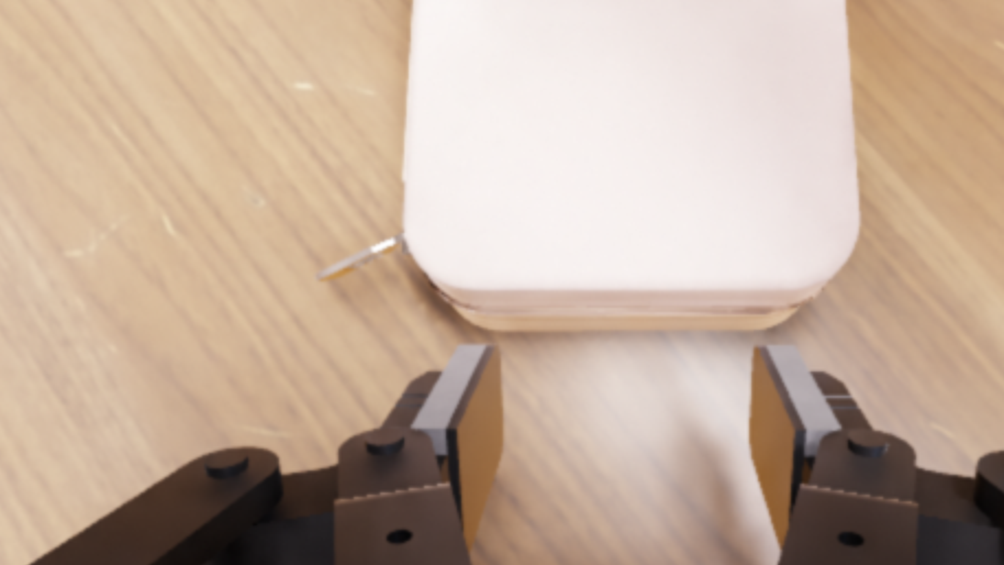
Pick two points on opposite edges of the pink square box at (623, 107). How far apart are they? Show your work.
Actual size ≈ 9.7 cm
Opposite edges: (406, 107), (852, 107)
Size in the image = 852 - 406 = 446 px
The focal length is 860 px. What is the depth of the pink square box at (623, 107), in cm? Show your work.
Depth = focal length · actual size / size in the image = 860 · 9.7 / 446 = 18.7 cm
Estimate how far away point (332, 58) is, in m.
0.246
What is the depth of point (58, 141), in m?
0.242
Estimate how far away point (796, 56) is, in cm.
18.8
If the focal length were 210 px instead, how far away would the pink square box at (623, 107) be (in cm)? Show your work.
Depth = focal length · actual size / size in the image = 210 · 9.7 / 446 = 4.6 cm
